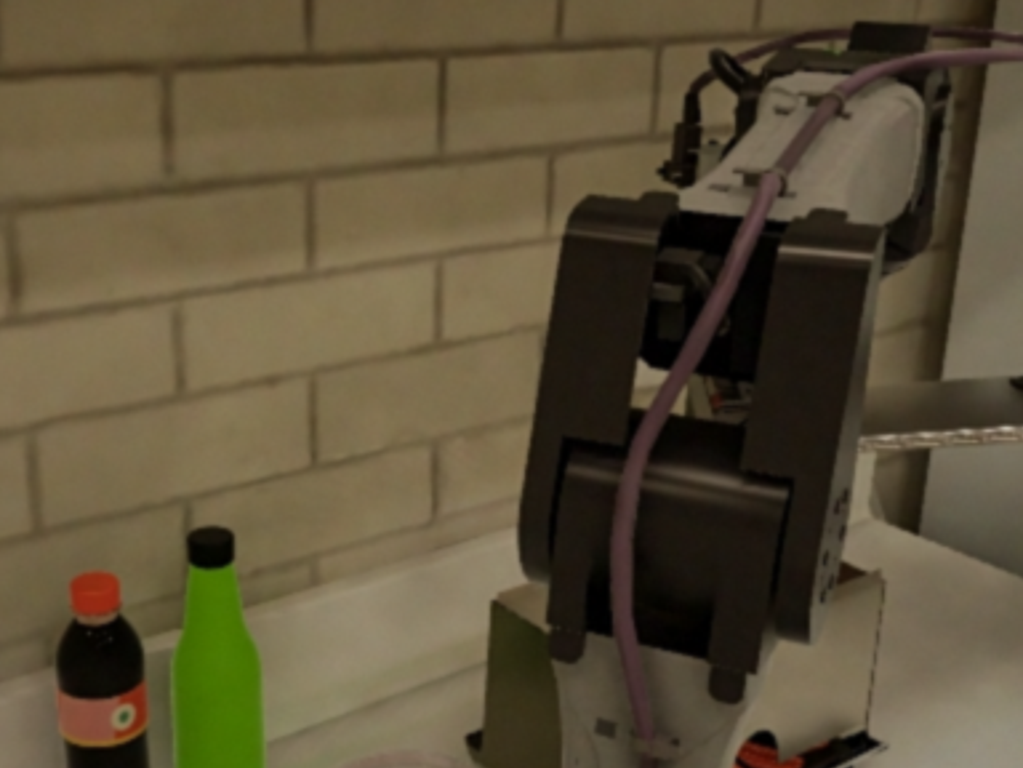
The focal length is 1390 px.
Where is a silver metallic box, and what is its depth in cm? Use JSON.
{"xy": [939, 425], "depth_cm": 103.1}
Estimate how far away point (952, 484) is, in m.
1.389
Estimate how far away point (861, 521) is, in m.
1.394
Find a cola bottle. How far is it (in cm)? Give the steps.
Pixel: (91, 652)
Edges: (61, 733), (146, 727)
Span in the image = √((146 - 61)² + (733 - 727)²) = 85 px
Actual span ≈ 5.1 cm
Distance from the camera = focal length × actual span / span in the image = 1390 × 5.1 / 85 = 83.4 cm
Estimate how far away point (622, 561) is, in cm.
40.9
